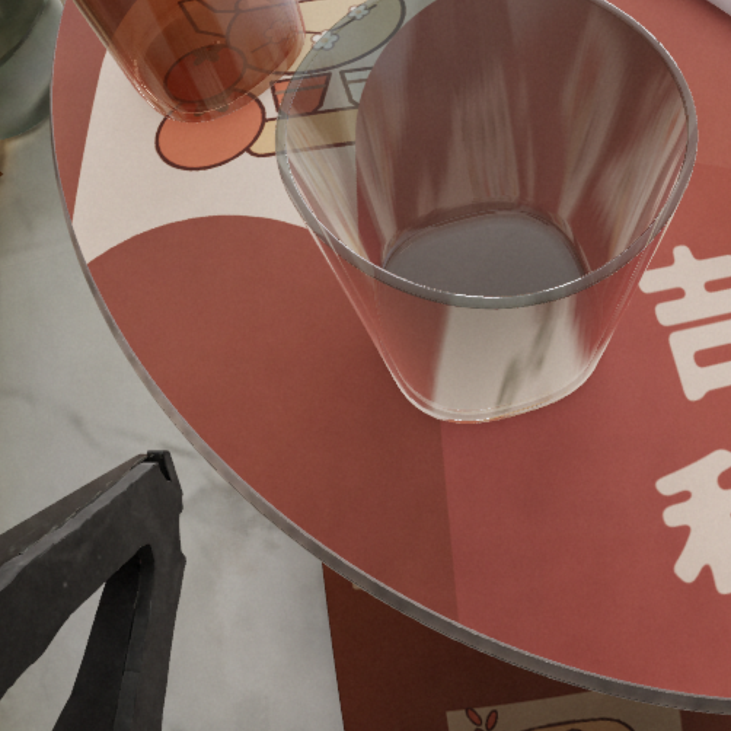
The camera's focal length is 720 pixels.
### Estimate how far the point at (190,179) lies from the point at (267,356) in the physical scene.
67 mm

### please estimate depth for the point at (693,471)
172 mm

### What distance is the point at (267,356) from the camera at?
200 mm

